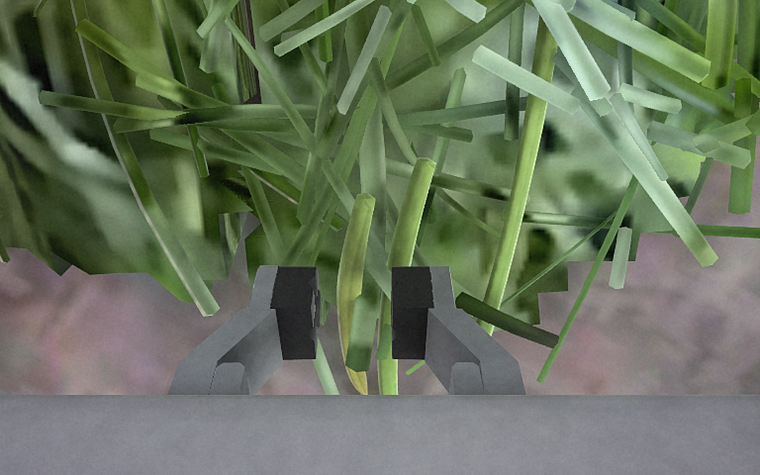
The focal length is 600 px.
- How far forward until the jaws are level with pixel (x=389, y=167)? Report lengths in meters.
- 0.028 meters
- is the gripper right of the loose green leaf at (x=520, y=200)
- no
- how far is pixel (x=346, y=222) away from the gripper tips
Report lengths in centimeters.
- 2.4 centimeters
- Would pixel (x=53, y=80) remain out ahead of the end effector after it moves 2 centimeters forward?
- yes
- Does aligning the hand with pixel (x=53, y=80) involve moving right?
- no
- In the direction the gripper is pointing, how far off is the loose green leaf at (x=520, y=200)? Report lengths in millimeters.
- 22 millimeters
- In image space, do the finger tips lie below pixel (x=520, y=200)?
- yes
